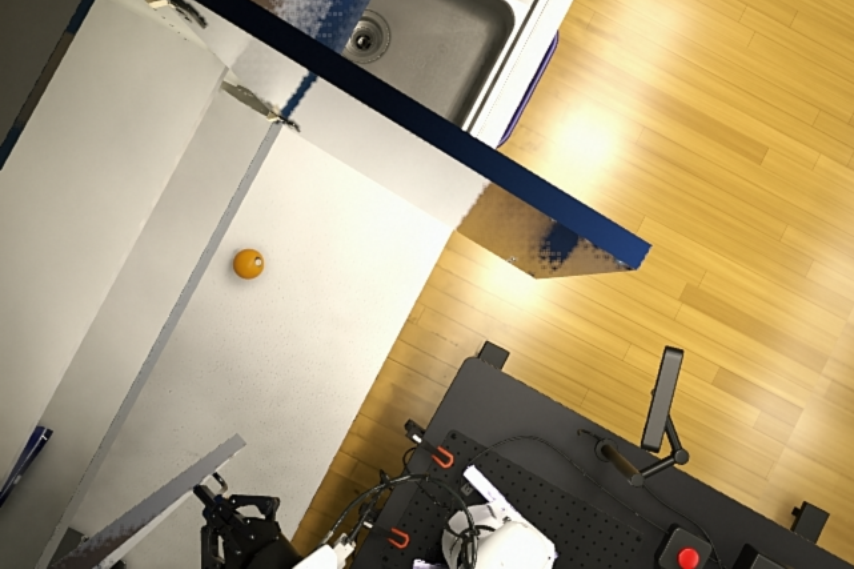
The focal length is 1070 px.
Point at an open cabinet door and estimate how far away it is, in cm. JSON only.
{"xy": [361, 119], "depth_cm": 86.7}
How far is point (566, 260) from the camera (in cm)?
101.5
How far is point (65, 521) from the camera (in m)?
1.508
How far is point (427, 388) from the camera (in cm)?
301.1
